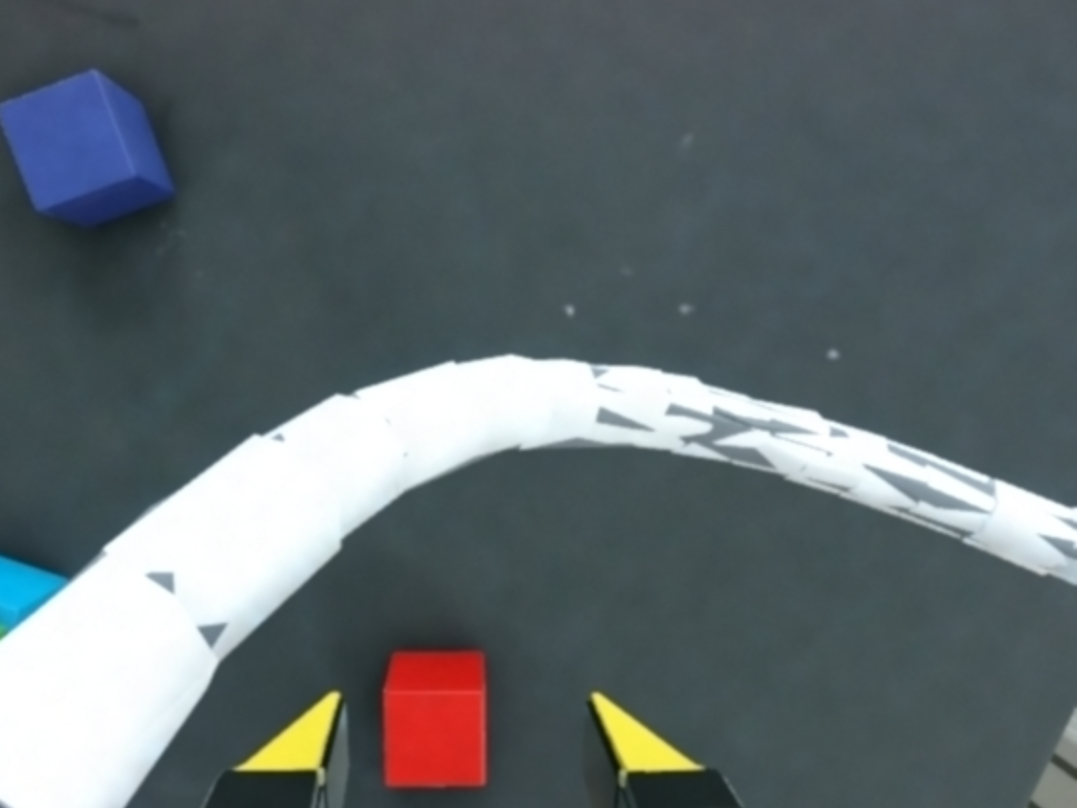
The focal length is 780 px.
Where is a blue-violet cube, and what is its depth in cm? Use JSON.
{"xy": [86, 167], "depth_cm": 21.2}
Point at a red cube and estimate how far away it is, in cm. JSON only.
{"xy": [422, 713], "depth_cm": 23.0}
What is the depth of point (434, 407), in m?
0.05
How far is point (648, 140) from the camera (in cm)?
23.9
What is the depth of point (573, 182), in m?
0.24
